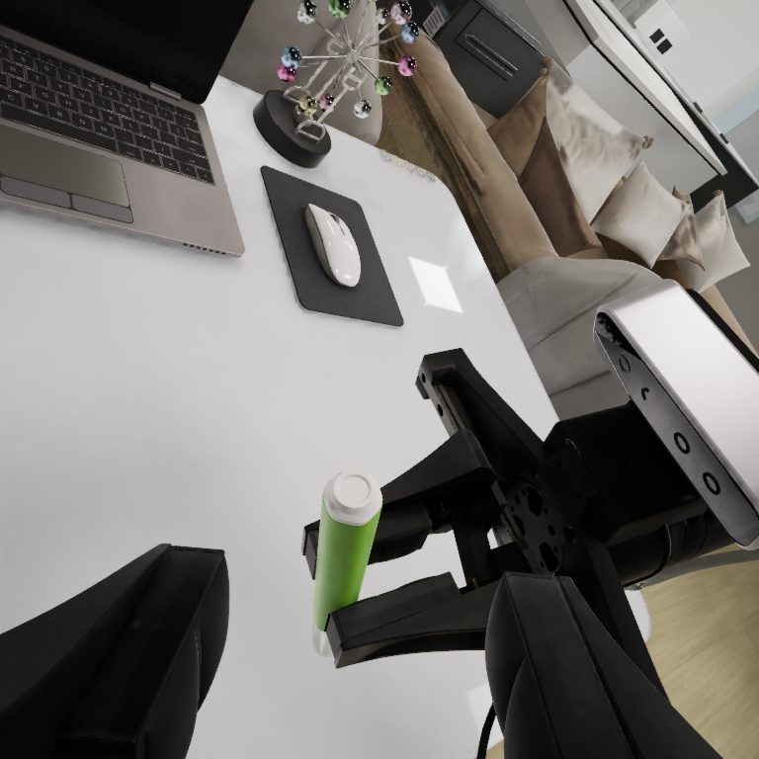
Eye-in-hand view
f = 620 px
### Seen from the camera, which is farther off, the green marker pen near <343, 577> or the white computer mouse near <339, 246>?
Between the green marker pen near <343, 577> and the white computer mouse near <339, 246>, the one lying at greater depth is the white computer mouse.

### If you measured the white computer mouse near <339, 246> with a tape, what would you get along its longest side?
The longest measurement of the white computer mouse near <339, 246> is around 10.0 cm.

